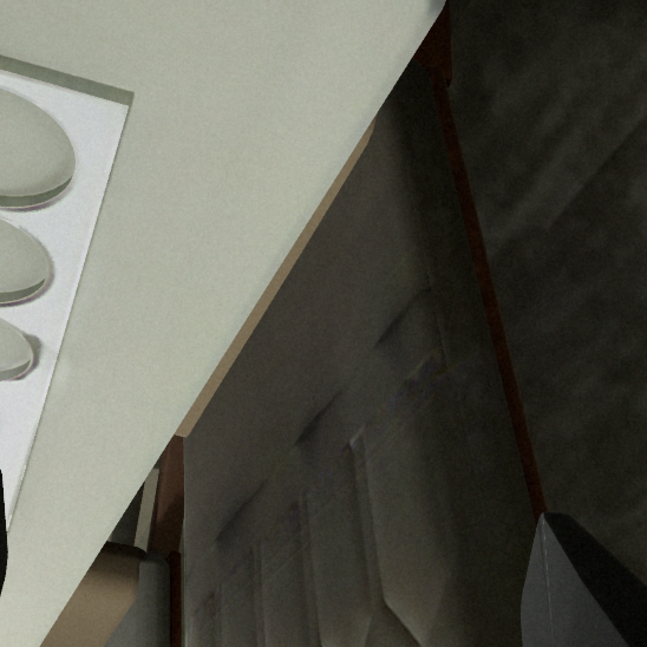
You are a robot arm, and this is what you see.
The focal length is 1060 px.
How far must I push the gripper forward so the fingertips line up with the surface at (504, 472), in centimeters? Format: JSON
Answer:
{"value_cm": 32.2}
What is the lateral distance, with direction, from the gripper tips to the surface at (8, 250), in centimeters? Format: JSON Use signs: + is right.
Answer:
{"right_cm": -8.7}
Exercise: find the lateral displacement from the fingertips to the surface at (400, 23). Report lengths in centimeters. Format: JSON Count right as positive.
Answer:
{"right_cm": 1.9}
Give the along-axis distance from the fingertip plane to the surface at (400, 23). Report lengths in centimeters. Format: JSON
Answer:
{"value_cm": 13.8}
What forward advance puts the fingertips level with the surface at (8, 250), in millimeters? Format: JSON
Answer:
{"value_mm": 176}
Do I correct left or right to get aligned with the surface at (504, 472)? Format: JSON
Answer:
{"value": "right"}
